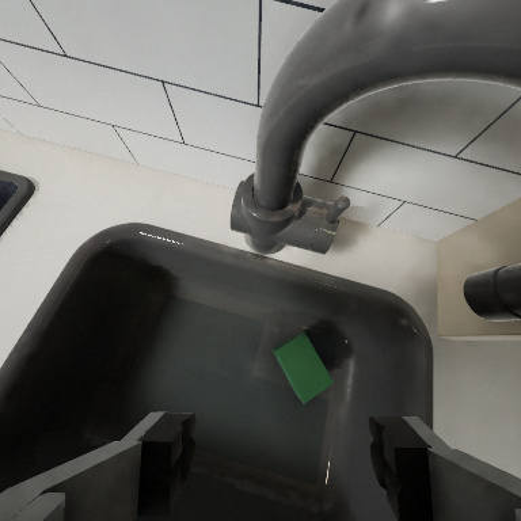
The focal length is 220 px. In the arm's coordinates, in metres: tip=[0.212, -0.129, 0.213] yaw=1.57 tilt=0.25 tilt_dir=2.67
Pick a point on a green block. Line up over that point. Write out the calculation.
Green block: pixel (304, 365)
Going straight down, the gripper lands at: (265, 378)
Offset right in the picture: about 0.026 m
Offset up in the picture: about 0.013 m
Picture right, in the arm's axes = (cos(yaw), sin(yaw)) = (cos(1.57), sin(1.57)) = (0.001, 1.000)
Picture up, in the arm's axes = (-sin(yaw), cos(yaw)) = (-1.000, 0.001)
Move = offset right * picture right + offset up * picture up = 0.026 * (0.001, 1.000) + 0.013 * (-1.000, 0.001) = (-0.013, 0.026) m
Target = tip + move = (0.212, -0.129) + (-0.013, 0.026) = (0.199, -0.103) m
Length of the move = sqrt((-0.013)^2 + 0.026^2) = 0.029 m
Lined up to begin with (within 0.02 m)? 0.029 >= 0.02, so no
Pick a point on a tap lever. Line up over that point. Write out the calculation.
Tap lever: pixel (324, 234)
Going straight down, the gripper lands at: (265, 378)
Offset right in the picture: about 0.028 m
Offset up in the picture: about 0.087 m
Picture right, in the arm's axes = (cos(yaw), sin(yaw)) = (cos(1.57), sin(1.57)) = (0.001, 1.000)
Picture up, in the arm's axes = (-sin(yaw), cos(yaw)) = (-1.000, 0.001)
Move = offset right * picture right + offset up * picture up = 0.028 * (0.001, 1.000) + 0.087 * (-1.000, 0.001) = (-0.087, 0.028) m
Target = tip + move = (0.212, -0.129) + (-0.087, 0.028) = (0.125, -0.101) m
Length of the move = sqrt((-0.087)^2 + 0.028^2) = 0.091 m
Lined up to begin with (within 0.02 m)? 0.091 >= 0.02, so no
